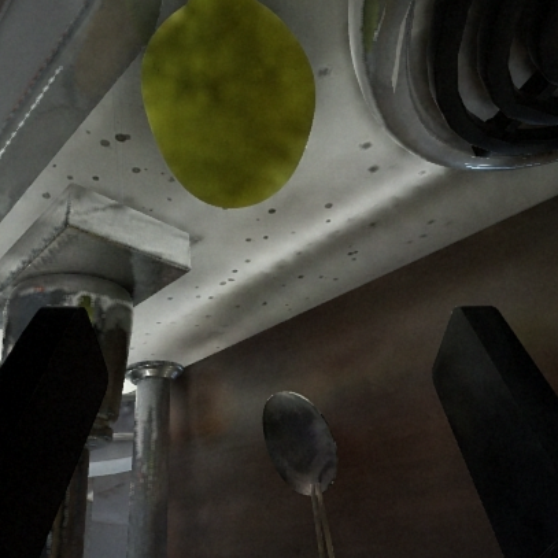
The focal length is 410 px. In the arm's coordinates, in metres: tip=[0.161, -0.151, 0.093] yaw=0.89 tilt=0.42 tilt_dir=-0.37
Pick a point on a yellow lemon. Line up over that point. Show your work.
Yellow lemon: pixel (199, 88)
Going straight down, the gripper lands at: (253, 200)
Offset right in the image ≈ -0.010 m
Offset up in the image ≈ 0.029 m
Image right, in the arm's axes = (cos(yaw), sin(yaw)) = (cos(0.89), sin(0.89)) = (0.629, 0.777)
Image up, in the arm's axes = (-sin(yaw), cos(yaw)) = (-0.777, 0.629)
Move = offset right × image right + offset up × image up = -0.010 × (0.629, 0.777) + 0.029 × (-0.777, 0.629) = (-0.029, 0.010) m
Goal = tip + move = (0.161, -0.151) + (-0.029, 0.010) = (0.132, -0.141) m
Distance to move = √((-0.029)² + 0.010²) = 0.031 m
Already lined up (within 0.02 m)? 0.031 ≥ 0.02, so no
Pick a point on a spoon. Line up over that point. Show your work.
Spoon: pixel (295, 451)
Going straight down, the gripper lands at: (253, 200)
Offset right in the image ≈ 0.010 m
Offset up in the image ≈ -0.109 m
Image right, in the arm's axes = (cos(yaw), sin(yaw)) = (cos(0.89), sin(0.89)) = (0.629, 0.777)
Image up, in the arm's axes = (-sin(yaw), cos(yaw)) = (-0.777, 0.629)
Move = offset right × image right + offset up × image up = 0.010 × (0.629, 0.777) + (-0.109) × (-0.777, 0.629) = (0.091, -0.061) m
Goal = tip + move = (0.161, -0.151) + (0.091, -0.061) = (0.252, -0.212) m
Distance to move = √(0.091² + (-0.061)²) = 0.110 m
Already lined up (within 0.02 m)? 0.110 ≥ 0.02, so no
